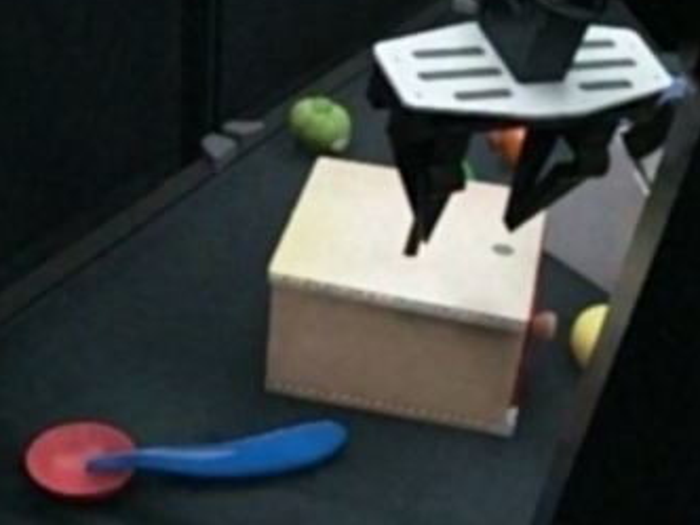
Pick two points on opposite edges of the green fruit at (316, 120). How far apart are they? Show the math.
True span ≈ 4.9 cm
Opposite edges: (295, 105), (345, 143)
Span in the image = √((345 − 295)² + (143 − 105)²) = 63 px
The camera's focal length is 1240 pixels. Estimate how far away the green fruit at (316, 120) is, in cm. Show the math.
Depth = focal length × true span / span in the image = 1240 × 4.9 / 63 = 96.4 cm
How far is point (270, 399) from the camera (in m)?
0.732
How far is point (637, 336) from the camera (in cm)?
26.3
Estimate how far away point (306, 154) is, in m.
0.987
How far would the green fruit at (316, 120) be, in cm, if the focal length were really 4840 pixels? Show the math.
Depth = focal length × true span / span in the image = 4840 × 4.9 / 63 = 376.4 cm
